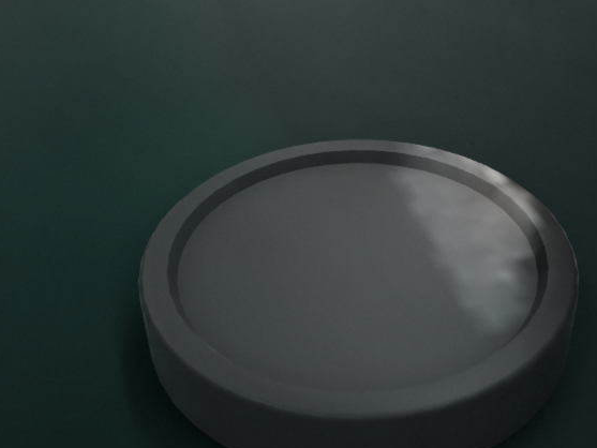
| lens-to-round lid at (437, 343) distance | 19.9 centimeters |
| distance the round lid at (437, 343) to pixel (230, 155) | 11.8 centimeters |
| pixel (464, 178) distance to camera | 24.6 centimeters |
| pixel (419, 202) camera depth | 24.1 centimeters |
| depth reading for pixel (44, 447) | 20.3 centimeters |
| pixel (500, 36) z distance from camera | 35.2 centimeters |
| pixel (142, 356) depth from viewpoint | 22.5 centimeters |
